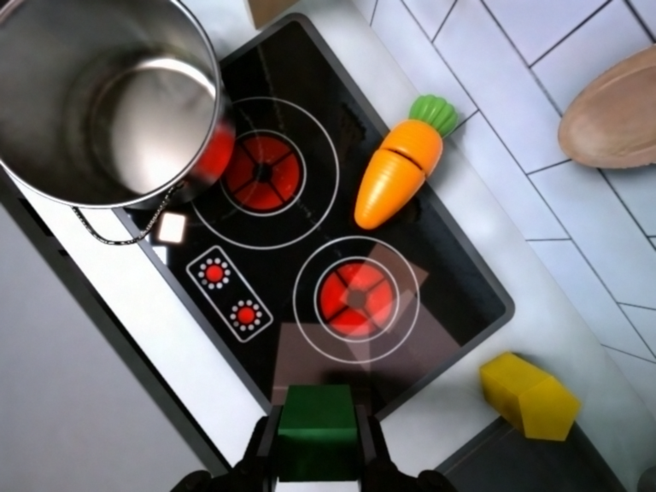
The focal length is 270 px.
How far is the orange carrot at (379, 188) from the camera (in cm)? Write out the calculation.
True size ≈ 3.1 cm
Edge pixels: (362, 180), (406, 202)
Apparent size = √((406 − 362)² + (202 − 180)²) = 49 px
Depth = focal length × true size ÷ apparent size = 270 × 3.1 ÷ 49 = 17.1 cm
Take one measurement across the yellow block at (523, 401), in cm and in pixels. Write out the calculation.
True size ≈ 4.1 cm
Edge pixels: (507, 420), (548, 374)
Apparent size = √((548 − 507)² + (420 − 374)²) = 62 px
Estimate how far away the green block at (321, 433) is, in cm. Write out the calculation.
True size ≈ 3.7 cm
Edge pixels: (278, 433), (356, 433)
Apparent size = 356 − 278 = 78 px
Depth = focal length × true size ÷ apparent size = 270 × 3.7 ÷ 78 = 12.8 cm
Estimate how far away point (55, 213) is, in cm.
18.5
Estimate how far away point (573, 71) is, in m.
0.111
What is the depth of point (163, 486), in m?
0.300
